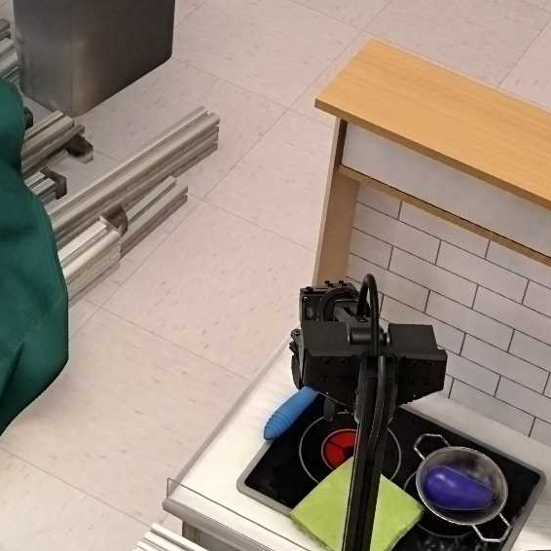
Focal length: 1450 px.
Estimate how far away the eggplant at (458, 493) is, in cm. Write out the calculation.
Real size ≈ 6.9 cm
Edge pixels: (424, 477), (485, 507)
Apparent size = sqrt((485 - 424)^2 + (507 - 477)^2) = 68 px
Depth = focal length * real size / apparent size = 1450 * 6.9 / 68 = 147.1 cm
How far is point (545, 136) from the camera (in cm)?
128.1
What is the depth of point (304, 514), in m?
1.448
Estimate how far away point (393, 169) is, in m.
1.336
